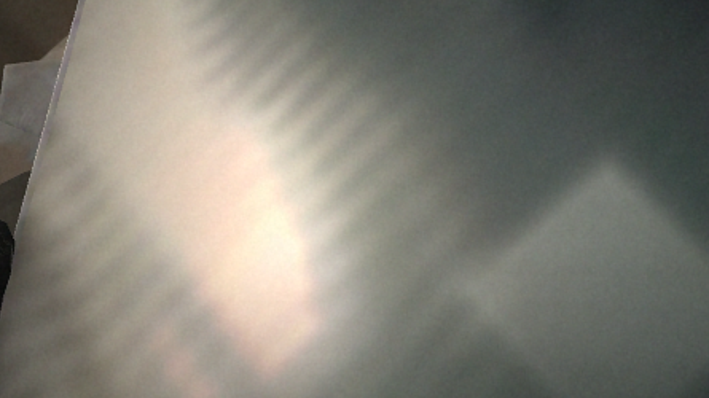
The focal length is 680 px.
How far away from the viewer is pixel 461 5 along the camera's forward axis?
0.064 meters

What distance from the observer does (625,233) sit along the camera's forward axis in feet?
0.171

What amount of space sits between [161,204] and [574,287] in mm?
37

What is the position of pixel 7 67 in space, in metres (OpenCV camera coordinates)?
(-0.234, -0.089, 0.463)

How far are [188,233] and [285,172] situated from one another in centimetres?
1.0

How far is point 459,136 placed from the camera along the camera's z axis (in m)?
0.059

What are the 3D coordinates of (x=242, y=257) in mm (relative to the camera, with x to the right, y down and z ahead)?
(-10, 5, 58)

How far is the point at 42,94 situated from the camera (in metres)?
0.432

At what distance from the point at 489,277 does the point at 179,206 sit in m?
0.029

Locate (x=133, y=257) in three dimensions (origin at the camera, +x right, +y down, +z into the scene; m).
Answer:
(-0.020, 0.005, 0.061)

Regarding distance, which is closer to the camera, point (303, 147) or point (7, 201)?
point (303, 147)

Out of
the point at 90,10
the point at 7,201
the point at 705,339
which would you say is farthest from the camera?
the point at 7,201

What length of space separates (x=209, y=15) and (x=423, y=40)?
2.3 centimetres

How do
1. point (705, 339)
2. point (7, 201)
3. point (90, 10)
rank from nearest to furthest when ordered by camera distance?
point (705, 339)
point (90, 10)
point (7, 201)

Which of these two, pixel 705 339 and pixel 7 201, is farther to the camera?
pixel 7 201

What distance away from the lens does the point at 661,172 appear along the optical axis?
0.053 metres

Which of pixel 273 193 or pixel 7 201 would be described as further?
pixel 7 201

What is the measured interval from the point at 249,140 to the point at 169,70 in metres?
0.013

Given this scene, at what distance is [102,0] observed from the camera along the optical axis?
0.075 m

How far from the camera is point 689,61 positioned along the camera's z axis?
5.7cm

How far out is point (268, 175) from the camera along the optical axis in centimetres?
6.1

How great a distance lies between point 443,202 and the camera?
5.6 centimetres
